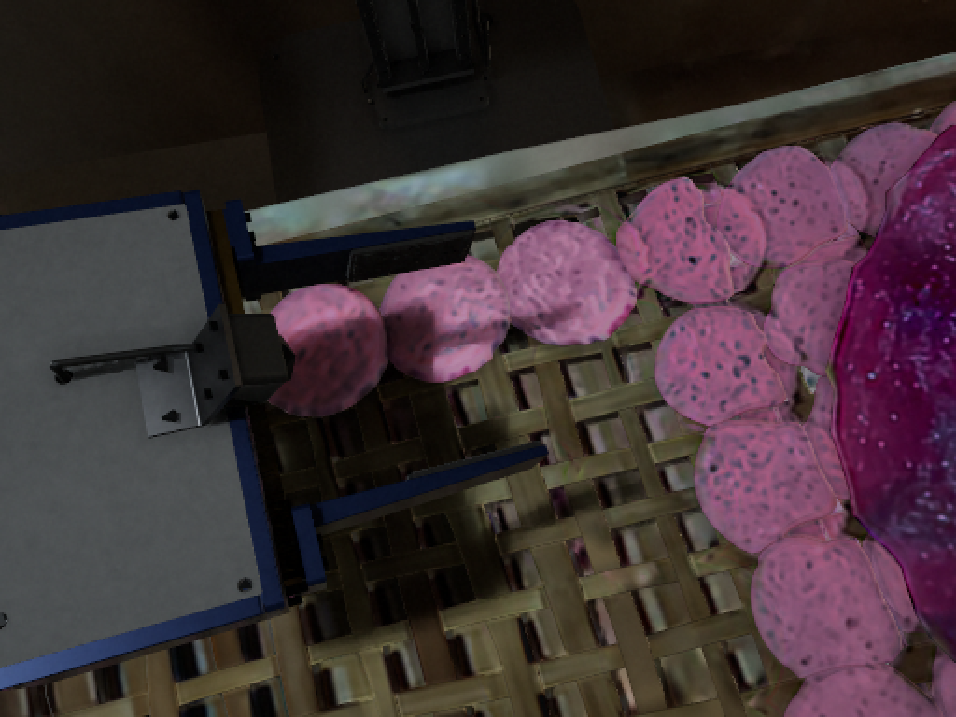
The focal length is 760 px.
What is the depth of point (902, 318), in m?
0.421
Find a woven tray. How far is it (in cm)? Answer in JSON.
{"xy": [596, 697], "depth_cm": 40.3}
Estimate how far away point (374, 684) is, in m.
0.415
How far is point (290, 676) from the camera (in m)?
0.419
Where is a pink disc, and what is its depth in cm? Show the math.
Position in the image: (576, 294)
Opposite edges: (550, 220), (584, 345)
Apparent size = sqrt((584 - 550)**2 + (345 - 220)**2) = 130 px
Actual size ~ 8.3 cm
Depth = focal length * actual size / apparent size = 760 * 8.3 / 130 = 48.5 cm
